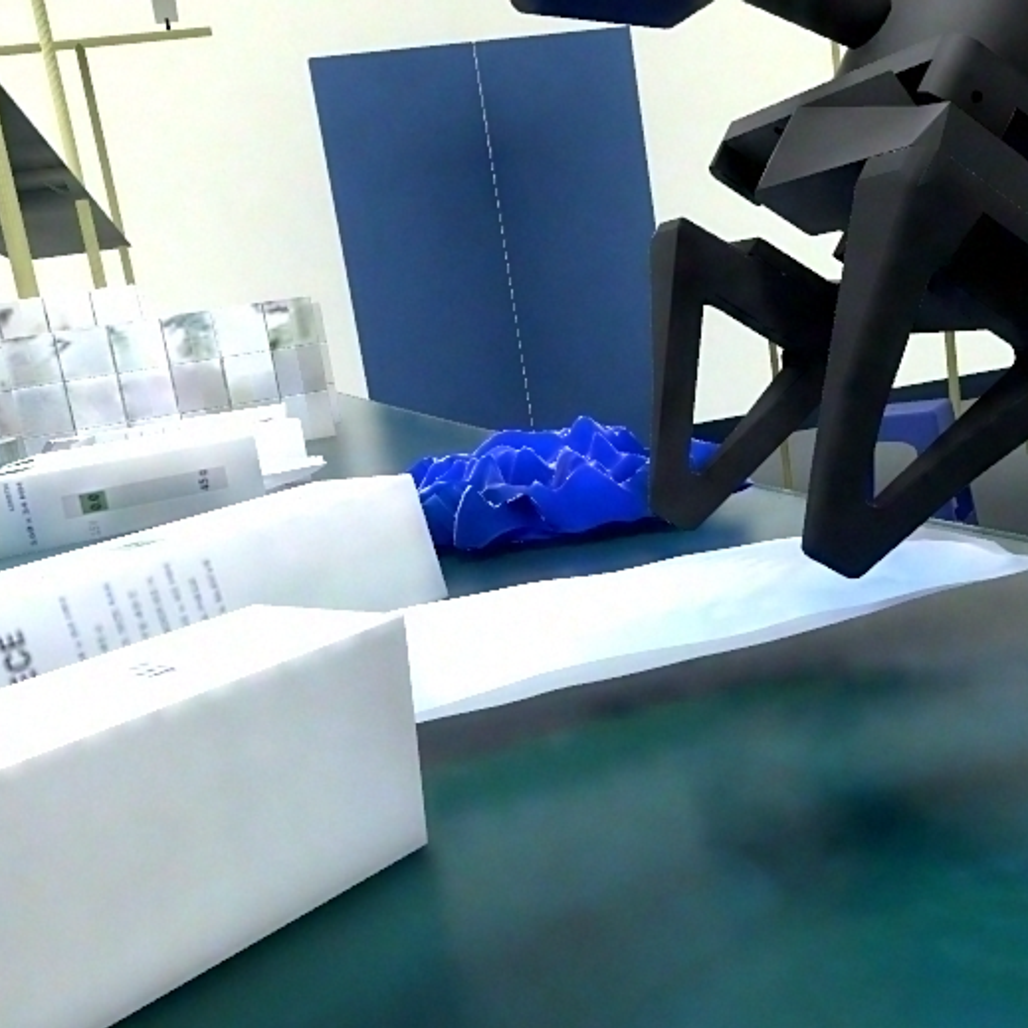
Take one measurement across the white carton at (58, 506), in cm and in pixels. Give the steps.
Real size ≈ 4.3 cm
Opposite edges: (50, 467), (67, 544)
Apparent size = √((67 − 50)² + (544 − 467)²) = 79 px
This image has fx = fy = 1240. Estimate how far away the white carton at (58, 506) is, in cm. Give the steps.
Depth = focal length × real size / apparent size = 1240 × 4.3 / 79 = 67.5 cm
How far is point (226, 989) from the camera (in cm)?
17.4
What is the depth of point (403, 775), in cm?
20.6
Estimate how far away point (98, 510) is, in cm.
69.4
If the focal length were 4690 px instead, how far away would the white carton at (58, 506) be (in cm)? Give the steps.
Depth = focal length × real size / apparent size = 4690 × 4.3 / 79 = 255.3 cm
